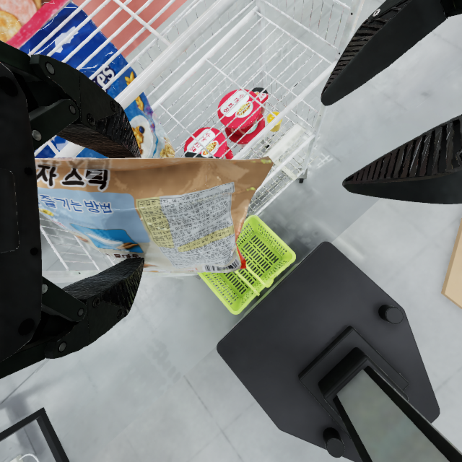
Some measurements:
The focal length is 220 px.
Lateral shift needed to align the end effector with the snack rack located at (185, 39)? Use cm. 2.7 centimetres to the right
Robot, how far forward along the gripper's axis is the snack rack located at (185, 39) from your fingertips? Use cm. 4.4 centimetres
